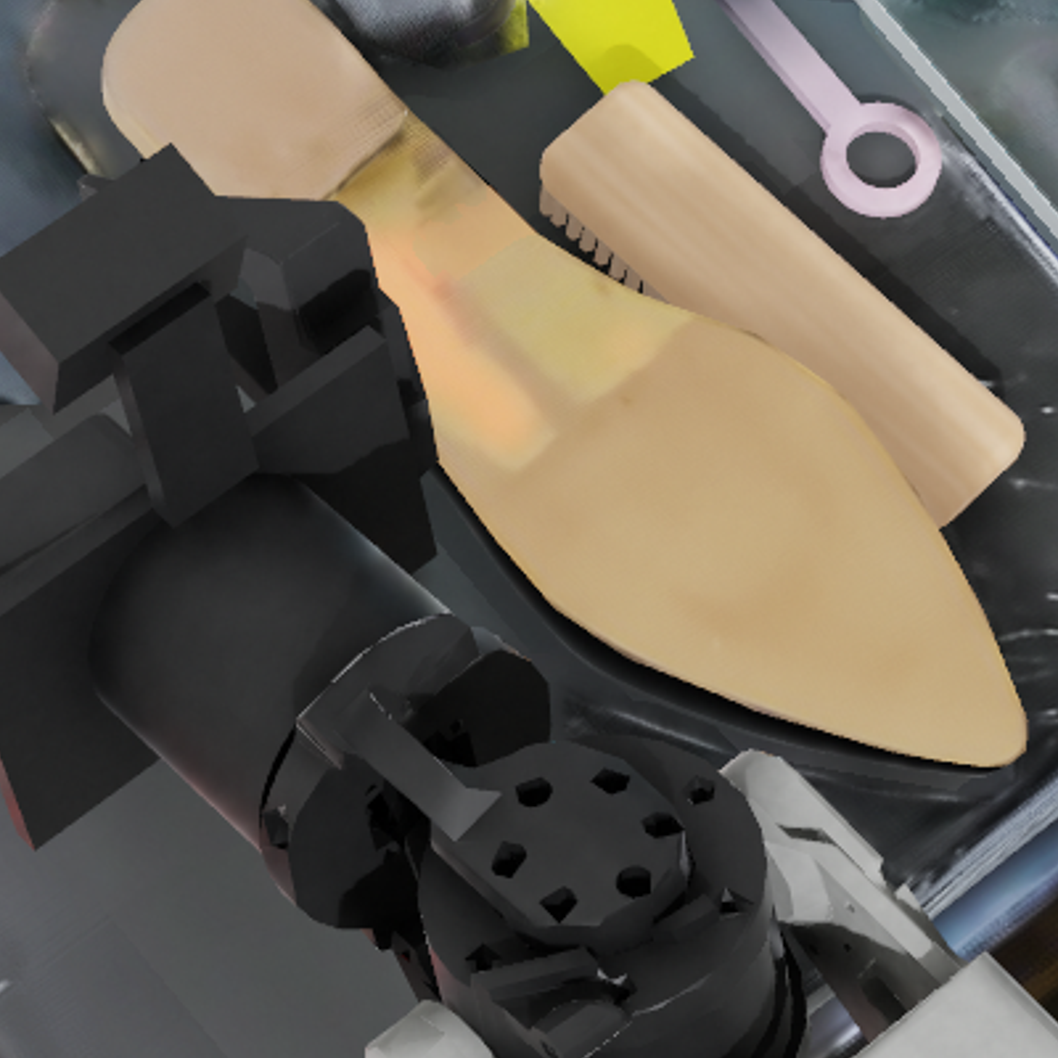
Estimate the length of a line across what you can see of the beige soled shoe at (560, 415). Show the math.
True size ≈ 27.0 cm
Endpoints: (103, 75), (1019, 756)
Size in pixels = sqrt((1019 - 103)^2 + (756 - 75)^2) = 1141 px
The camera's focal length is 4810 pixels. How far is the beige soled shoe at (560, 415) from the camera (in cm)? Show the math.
Depth = focal length * true size / size in pixels = 4810 * 27.0 / 1141 = 113.8 cm
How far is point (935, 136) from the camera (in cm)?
122.1
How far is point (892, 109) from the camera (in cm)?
122.2
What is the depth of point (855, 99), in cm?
122.3
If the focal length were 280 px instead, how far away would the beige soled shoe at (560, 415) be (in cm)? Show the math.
Depth = focal length * true size / size in pixels = 280 * 27.0 / 1141 = 6.6 cm
